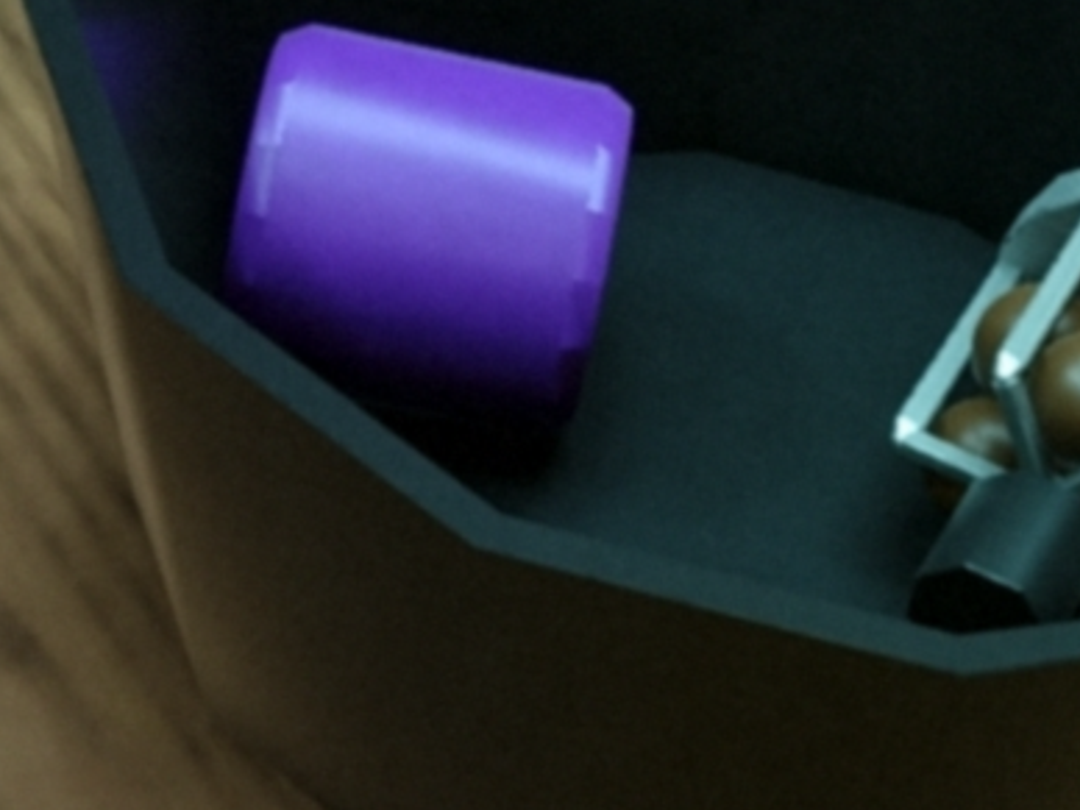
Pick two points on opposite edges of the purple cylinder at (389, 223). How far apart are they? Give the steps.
Actual size ≈ 3.0 cm
Endpoints: (239, 194), (606, 267)
Apparent size = √((606 − 239)² + (267 − 194)²) = 374 px
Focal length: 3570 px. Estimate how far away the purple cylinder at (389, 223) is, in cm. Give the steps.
Depth = focal length × actual size / apparent size = 3570 × 3.0 / 374 = 28.6 cm
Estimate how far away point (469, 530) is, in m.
0.235
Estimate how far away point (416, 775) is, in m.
0.264
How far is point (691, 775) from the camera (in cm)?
25.3
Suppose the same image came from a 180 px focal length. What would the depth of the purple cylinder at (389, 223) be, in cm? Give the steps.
Depth = focal length × actual size / apparent size = 180 × 3.0 / 374 = 1.4 cm
